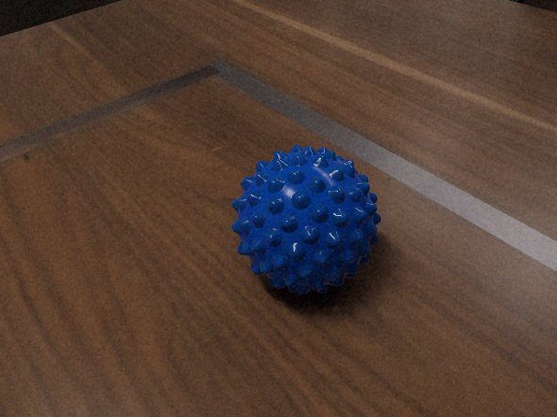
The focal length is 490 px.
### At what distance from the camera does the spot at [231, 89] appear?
Estimated at 36.8 centimeters.

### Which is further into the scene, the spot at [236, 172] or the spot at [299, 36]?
The spot at [299, 36] lies farther out.

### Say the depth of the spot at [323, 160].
Roughly 19.3 centimeters from the viewpoint.

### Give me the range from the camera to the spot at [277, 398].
Approximately 18.8 centimeters.

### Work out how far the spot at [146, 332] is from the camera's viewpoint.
Its depth is about 21.5 centimeters.

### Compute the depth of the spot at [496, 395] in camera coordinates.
I'd say 18.2 centimeters.

